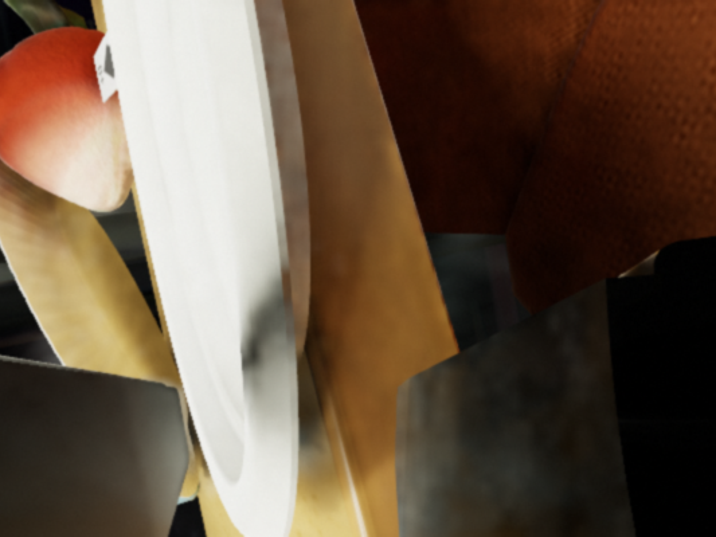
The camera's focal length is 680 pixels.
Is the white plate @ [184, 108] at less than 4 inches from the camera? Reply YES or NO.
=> NO
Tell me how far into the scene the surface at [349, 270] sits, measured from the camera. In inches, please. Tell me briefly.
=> I'd say 4.8 inches.
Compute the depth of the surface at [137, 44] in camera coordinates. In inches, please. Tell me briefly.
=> The depth is 7.7 inches.
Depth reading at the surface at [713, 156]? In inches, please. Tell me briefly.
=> Estimated at 14.3 inches.
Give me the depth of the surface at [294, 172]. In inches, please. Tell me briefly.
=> About 3.6 inches from the camera.
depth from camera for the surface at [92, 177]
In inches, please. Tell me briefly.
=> It's 11.6 inches away.
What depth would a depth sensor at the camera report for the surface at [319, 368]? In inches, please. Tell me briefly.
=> The depth is 4.6 inches.
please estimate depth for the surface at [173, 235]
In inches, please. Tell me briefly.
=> It's about 8.1 inches away.
